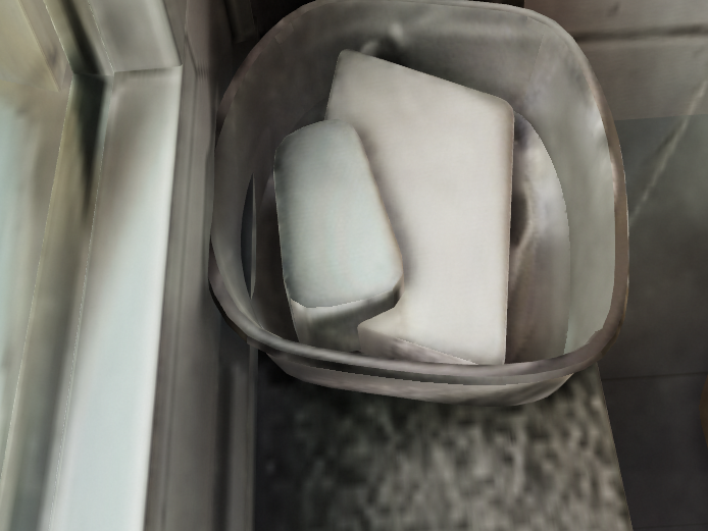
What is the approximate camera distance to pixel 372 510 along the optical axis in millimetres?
183

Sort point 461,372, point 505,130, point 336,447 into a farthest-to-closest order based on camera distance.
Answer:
point 505,130 > point 336,447 > point 461,372

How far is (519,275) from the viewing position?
8.16 inches

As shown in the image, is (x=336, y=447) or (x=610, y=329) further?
(x=336, y=447)

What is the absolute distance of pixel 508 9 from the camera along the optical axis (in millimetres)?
217

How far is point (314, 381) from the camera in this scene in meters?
0.192

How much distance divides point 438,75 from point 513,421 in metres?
0.089

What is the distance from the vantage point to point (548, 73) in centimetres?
21.7

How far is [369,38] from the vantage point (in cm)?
22.8

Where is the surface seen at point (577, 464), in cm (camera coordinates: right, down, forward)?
(4.4, 3.9, 18.4)

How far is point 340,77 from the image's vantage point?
22.5 cm

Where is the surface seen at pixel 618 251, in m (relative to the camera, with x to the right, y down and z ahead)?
(0.051, -0.003, 0.181)

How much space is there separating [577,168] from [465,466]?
0.230ft

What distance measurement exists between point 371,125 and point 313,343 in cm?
5.5

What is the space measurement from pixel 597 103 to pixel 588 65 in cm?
1.0

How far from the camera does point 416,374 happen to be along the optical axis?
0.168 m

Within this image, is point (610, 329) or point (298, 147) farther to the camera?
point (298, 147)
